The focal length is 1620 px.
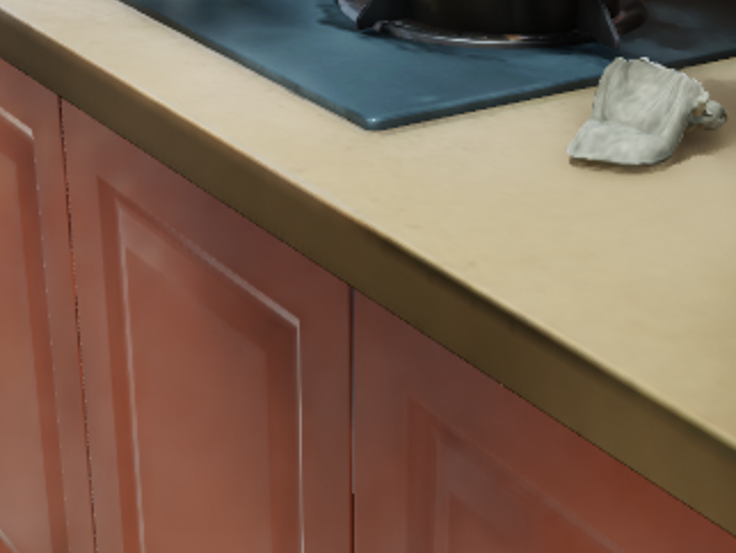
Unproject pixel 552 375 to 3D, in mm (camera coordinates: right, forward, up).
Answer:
(87, 766, -47)

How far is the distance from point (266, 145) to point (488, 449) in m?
0.24

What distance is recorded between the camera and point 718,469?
679 mm

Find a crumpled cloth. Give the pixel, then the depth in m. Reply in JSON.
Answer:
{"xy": [613, 135], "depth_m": 0.961}

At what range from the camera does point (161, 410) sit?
4.065 feet

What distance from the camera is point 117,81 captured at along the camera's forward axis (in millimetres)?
1110

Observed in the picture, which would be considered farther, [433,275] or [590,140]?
[590,140]

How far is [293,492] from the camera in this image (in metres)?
1.09

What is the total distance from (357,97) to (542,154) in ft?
0.45

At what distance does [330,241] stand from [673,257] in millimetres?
196

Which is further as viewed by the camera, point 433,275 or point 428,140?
point 428,140

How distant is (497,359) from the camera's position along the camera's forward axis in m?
0.80

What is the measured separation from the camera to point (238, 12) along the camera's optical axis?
4.019ft

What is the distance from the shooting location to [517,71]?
1101mm

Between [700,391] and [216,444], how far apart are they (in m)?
0.53

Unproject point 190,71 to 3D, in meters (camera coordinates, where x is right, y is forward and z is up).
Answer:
(-0.119, 1.118, 0.139)

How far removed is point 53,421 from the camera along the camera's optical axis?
1467 mm

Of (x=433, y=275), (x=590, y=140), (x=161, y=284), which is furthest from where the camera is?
(x=161, y=284)
